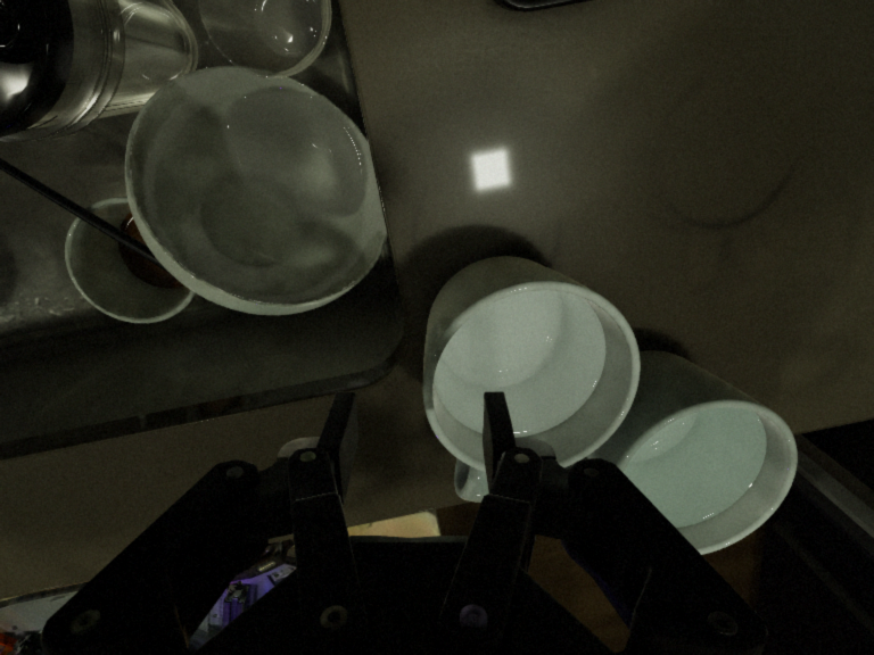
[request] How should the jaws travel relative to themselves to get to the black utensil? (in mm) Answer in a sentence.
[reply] It needs 243 millimetres to the left, 56 millimetres up and 175 millimetres forward.
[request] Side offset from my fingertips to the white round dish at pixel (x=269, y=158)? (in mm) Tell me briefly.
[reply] Around 116 millimetres to the left.
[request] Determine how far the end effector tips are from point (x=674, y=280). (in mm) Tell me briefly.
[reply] Something like 168 millimetres.
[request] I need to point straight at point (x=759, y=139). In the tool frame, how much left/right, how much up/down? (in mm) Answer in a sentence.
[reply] The sideways and vertical offset from the gripper's axis to point (x=759, y=139) is 163 millimetres to the right and 91 millimetres up.
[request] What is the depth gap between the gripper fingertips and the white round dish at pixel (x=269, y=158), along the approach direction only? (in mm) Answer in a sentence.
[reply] It's 232 millimetres.
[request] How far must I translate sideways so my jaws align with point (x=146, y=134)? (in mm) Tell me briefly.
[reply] Roughly 172 millimetres to the left for point (x=146, y=134).
